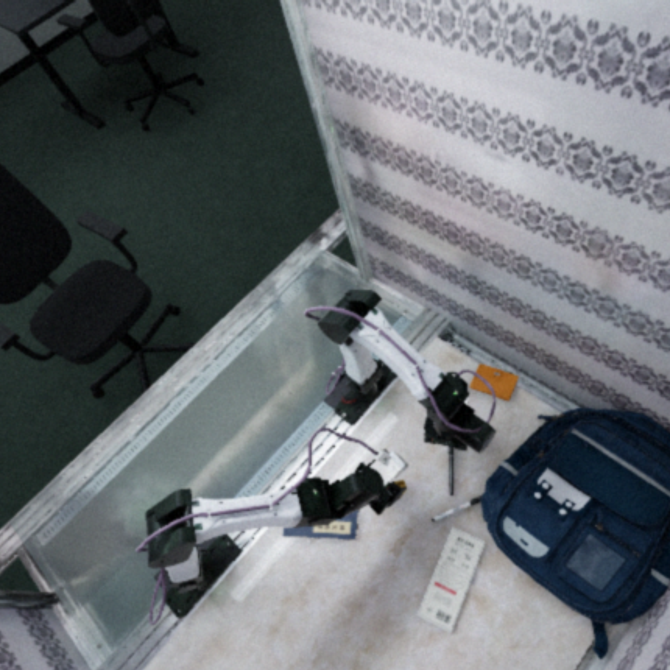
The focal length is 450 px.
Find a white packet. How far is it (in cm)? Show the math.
Location: (432, 608)
Endpoints: (433, 624), (469, 534)
Span in the image = √((469 - 433)² + (624 - 534)²) = 97 px
Actual span ≈ 20.4 cm
Distance from the camera = focal length × actual span / span in the image = 450 × 20.4 / 97 = 94.6 cm
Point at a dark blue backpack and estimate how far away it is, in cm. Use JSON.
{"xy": [581, 507], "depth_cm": 95.4}
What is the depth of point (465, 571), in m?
0.99
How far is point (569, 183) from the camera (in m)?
0.69
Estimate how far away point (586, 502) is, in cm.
95.9
